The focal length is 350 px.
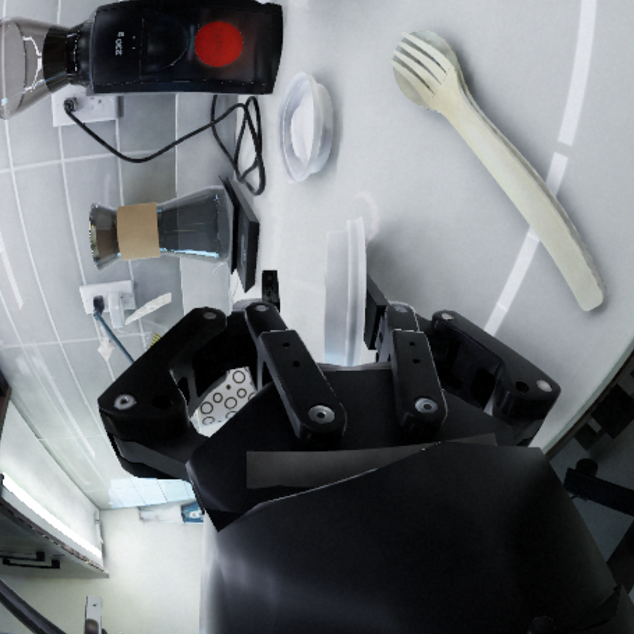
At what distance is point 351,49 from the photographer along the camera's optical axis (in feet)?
0.61

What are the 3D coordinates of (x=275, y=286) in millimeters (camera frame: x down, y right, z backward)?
(-13, -18, -146)

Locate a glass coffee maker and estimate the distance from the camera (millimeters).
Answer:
(153,234), 460 millimeters

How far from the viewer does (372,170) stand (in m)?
0.20

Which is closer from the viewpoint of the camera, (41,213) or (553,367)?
(553,367)

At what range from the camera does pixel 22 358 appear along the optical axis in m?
0.61

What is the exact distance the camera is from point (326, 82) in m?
0.22

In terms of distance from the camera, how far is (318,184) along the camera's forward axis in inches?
10.60

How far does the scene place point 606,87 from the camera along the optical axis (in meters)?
0.07

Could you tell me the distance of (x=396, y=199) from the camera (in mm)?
184

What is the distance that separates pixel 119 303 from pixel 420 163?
2.011 ft

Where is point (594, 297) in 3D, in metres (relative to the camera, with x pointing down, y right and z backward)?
(-0.004, 0.091, -0.088)

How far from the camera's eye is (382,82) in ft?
0.55

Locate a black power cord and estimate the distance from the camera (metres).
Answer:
[234,162], 0.514 metres

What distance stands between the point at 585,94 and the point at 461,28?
70mm

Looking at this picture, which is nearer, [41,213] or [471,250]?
[471,250]

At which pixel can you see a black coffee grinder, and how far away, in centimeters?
(35, 45), 19.0 centimeters

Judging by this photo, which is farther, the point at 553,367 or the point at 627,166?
the point at 553,367

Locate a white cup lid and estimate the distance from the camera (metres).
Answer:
(343, 247), 0.166 metres

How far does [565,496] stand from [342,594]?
40 mm

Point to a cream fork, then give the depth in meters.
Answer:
[527, 190], 0.099 meters

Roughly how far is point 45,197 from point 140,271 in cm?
24.0
